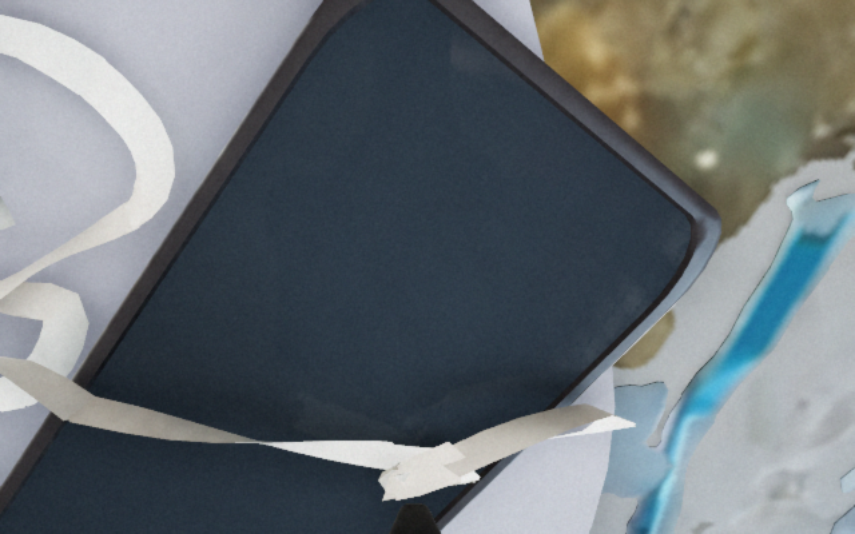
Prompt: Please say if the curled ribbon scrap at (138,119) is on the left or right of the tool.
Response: left

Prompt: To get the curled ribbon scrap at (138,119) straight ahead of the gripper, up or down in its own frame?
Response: up

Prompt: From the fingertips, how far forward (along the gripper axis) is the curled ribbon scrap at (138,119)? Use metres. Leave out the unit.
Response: 0.016

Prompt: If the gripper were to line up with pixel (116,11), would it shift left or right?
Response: left

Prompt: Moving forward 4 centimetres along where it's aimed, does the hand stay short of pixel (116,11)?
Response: no

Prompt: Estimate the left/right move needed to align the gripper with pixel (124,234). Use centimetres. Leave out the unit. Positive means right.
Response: -5.0

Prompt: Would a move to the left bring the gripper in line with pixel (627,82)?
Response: no

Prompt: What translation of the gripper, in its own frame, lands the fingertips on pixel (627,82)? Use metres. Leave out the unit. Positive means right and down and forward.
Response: [0.040, -0.078, 0.027]

